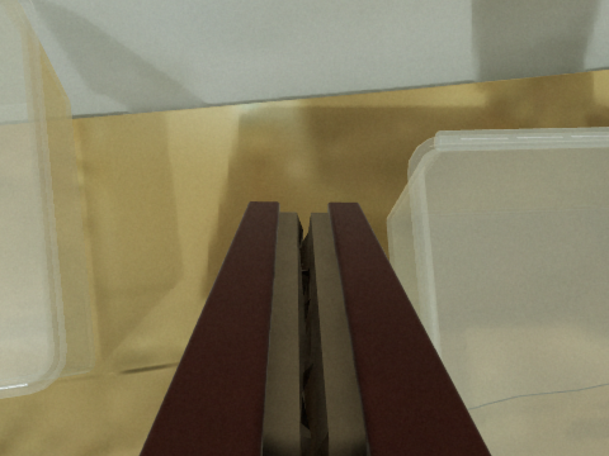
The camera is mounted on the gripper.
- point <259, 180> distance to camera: 6.1 inches.
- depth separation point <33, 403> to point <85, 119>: 0.8 inches.
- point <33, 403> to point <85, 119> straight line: 2.9 inches.
